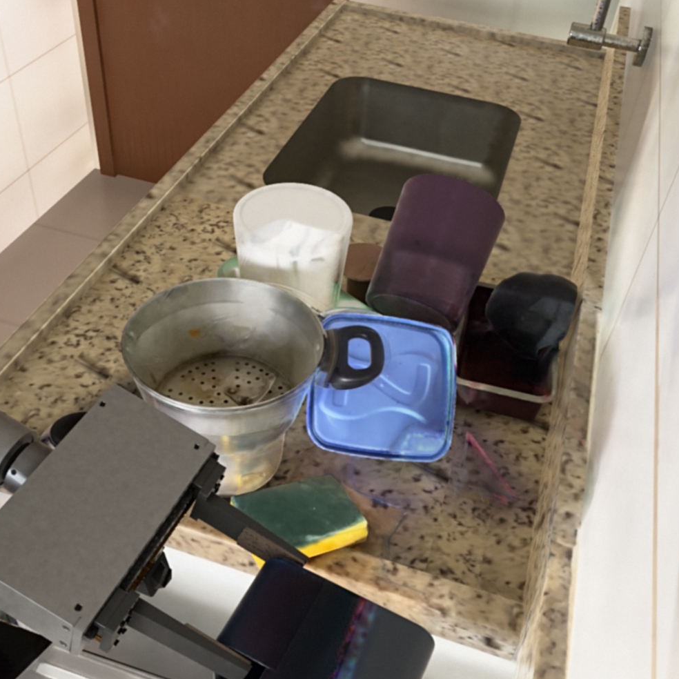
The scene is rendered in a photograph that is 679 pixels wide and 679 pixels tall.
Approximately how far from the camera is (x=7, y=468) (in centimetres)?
49.8

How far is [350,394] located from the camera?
0.804 m

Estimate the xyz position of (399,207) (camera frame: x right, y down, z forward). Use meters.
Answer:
(0.069, -0.154, 0.927)

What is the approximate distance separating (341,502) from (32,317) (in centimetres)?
44.3

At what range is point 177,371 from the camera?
796mm

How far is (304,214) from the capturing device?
842 mm

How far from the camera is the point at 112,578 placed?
46.3cm

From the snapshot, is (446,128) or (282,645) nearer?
(282,645)

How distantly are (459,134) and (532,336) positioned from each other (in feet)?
2.506

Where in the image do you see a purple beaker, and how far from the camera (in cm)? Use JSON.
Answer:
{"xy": [446, 214], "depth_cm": 88.3}

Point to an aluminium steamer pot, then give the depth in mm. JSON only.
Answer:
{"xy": [253, 429], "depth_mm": 689}

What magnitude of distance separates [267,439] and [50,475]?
0.255 meters

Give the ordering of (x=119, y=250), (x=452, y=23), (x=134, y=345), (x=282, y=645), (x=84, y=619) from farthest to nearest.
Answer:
(x=452, y=23) > (x=119, y=250) > (x=134, y=345) > (x=282, y=645) > (x=84, y=619)

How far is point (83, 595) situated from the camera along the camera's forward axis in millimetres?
452

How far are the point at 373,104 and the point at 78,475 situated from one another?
1230 mm

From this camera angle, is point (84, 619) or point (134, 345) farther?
point (134, 345)

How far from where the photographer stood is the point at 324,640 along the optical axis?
47.9 centimetres

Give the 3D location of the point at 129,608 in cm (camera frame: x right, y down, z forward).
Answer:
(-12.1, 15.5, 45.9)

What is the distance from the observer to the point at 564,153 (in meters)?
1.373
